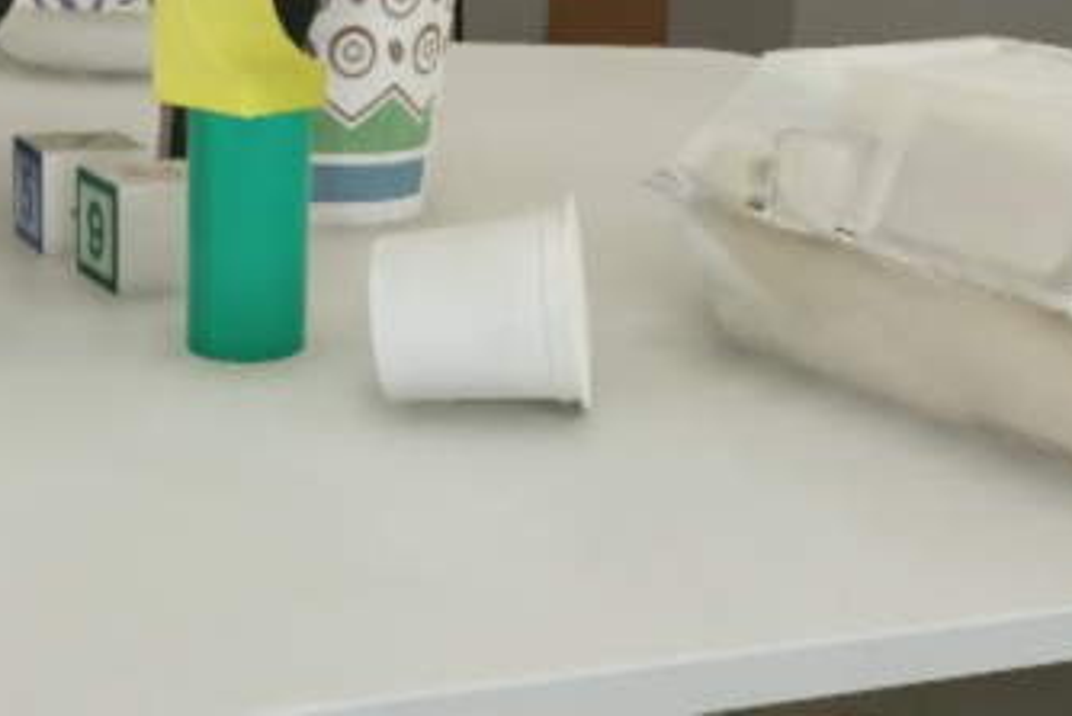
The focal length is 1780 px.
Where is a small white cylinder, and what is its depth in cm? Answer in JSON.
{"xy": [508, 329], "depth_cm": 39.2}
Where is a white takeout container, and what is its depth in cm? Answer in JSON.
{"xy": [1015, 223], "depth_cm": 39.2}
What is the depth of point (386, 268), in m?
0.395
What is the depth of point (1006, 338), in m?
0.396
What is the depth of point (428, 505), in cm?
35.2
